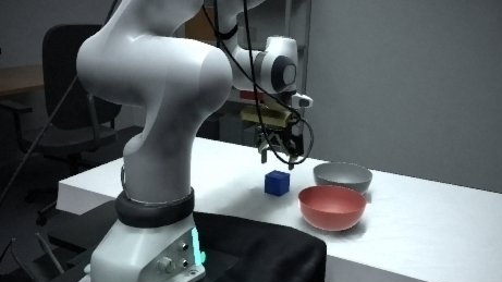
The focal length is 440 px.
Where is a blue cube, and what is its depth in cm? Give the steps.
Pixel: (274, 179)
Edge pixels: (264, 182), (289, 184)
Size in pixels = sqrt((289 - 264)^2 + (184 - 182)^2) = 25 px
Physical size: about 7.3 cm
Depth = focal length * physical size / size in pixels = 440 * 7.3 / 25 = 128.5 cm
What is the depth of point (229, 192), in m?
1.284
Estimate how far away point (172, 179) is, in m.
0.704
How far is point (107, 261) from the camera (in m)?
0.684
